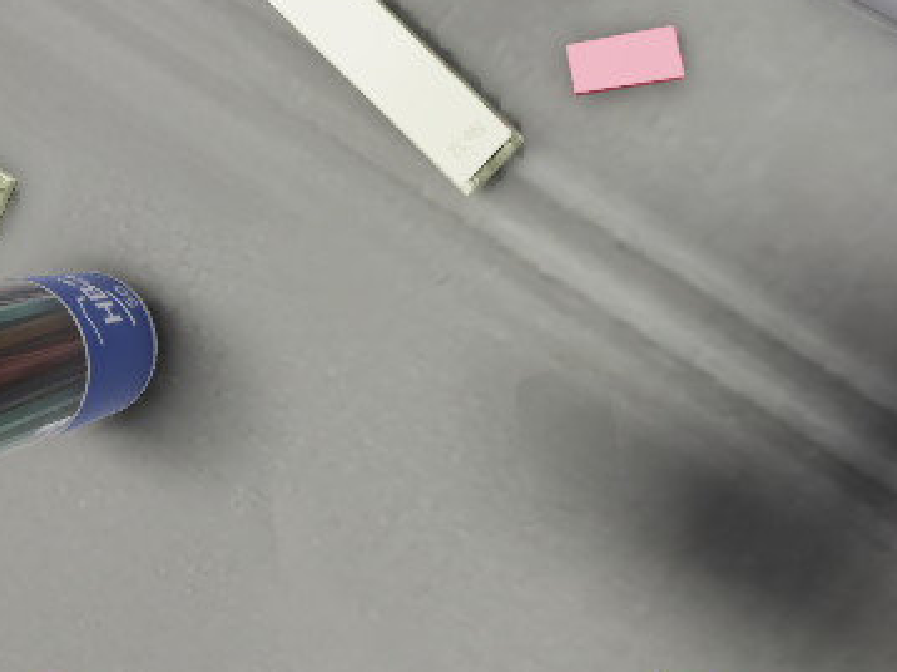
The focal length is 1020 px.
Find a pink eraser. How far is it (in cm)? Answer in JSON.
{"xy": [650, 53], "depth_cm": 37.4}
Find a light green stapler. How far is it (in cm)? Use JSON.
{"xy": [424, 104], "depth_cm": 36.3}
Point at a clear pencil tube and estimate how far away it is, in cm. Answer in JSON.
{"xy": [3, 389], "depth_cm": 30.2}
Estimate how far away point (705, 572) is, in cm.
36.8
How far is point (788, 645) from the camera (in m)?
0.359
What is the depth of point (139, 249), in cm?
42.6
